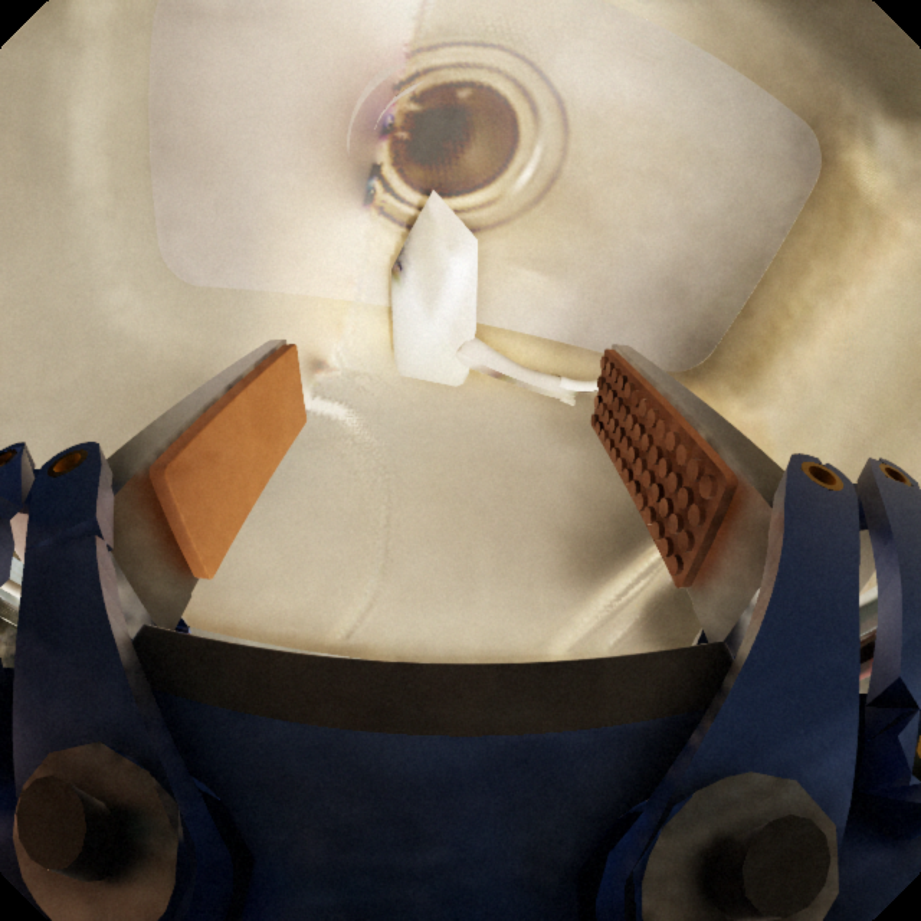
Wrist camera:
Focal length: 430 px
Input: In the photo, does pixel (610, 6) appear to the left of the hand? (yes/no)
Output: no
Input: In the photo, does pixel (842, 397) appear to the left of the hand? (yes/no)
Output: no
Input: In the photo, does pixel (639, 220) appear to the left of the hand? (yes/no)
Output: no
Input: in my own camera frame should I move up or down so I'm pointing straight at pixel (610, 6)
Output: up
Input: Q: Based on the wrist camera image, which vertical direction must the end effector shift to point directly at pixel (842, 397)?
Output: down
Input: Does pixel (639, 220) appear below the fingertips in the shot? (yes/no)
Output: no
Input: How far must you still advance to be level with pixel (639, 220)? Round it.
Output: ~10 centimetres
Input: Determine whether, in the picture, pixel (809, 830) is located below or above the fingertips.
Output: below
